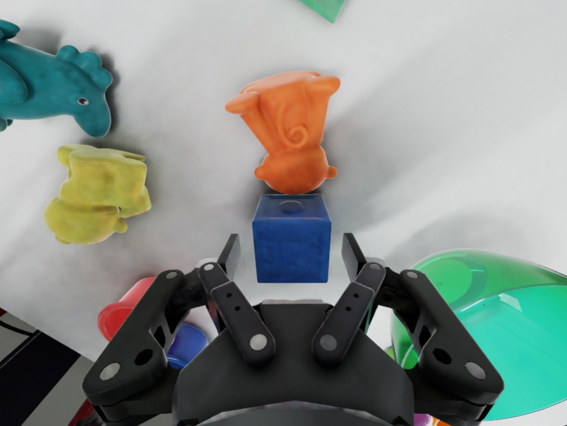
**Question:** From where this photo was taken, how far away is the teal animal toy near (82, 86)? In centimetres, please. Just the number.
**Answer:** 14.8

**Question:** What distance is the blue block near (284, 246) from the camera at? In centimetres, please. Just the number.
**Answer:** 15.9

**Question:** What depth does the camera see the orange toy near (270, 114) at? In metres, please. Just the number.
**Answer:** 0.136

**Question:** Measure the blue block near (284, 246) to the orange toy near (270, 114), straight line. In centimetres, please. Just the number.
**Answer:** 8.7

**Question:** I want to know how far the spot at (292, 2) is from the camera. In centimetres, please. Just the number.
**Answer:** 14.3

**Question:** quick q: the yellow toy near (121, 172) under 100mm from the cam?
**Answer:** Nope.

